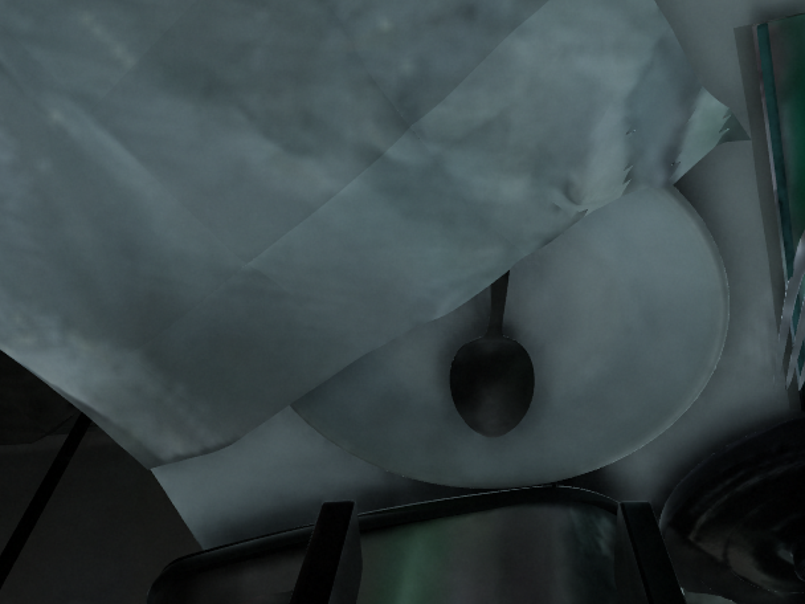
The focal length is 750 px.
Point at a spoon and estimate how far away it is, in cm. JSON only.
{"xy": [490, 374], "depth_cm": 30.2}
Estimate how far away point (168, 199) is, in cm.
22.7
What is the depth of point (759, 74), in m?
0.226
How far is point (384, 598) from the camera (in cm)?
31.3
